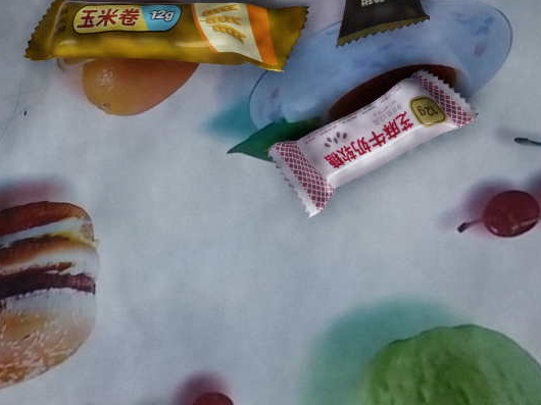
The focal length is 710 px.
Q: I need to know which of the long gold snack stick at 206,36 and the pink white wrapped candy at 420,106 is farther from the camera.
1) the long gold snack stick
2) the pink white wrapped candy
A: 1) the long gold snack stick
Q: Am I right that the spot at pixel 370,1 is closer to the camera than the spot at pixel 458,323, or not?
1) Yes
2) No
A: 2) No
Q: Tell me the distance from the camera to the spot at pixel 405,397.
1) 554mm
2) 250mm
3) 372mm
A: 2) 250mm
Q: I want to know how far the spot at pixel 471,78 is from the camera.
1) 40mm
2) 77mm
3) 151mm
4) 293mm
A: 4) 293mm
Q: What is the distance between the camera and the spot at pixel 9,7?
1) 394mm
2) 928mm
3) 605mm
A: 1) 394mm
